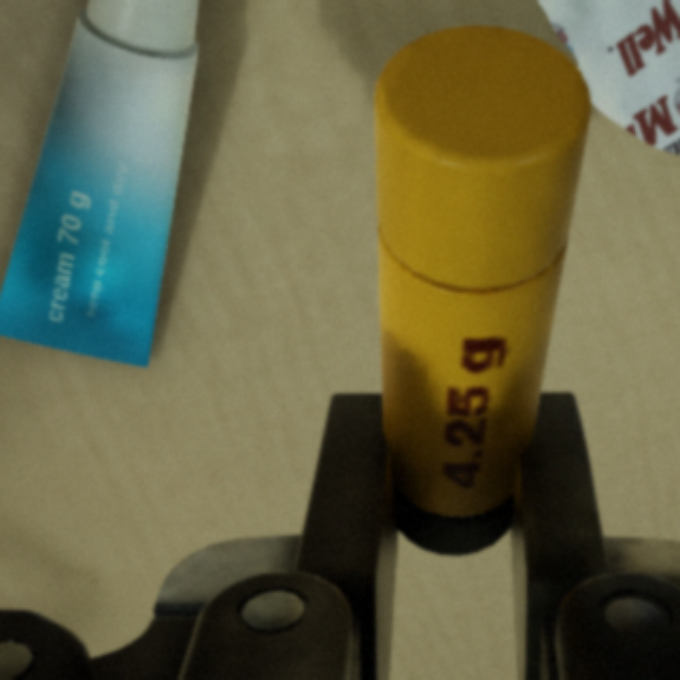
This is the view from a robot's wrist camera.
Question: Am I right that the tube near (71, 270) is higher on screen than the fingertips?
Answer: yes

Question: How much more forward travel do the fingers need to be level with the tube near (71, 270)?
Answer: ~19.5 centimetres

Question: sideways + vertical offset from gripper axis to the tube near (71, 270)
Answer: 11.6 centimetres left, then 4.5 centimetres down

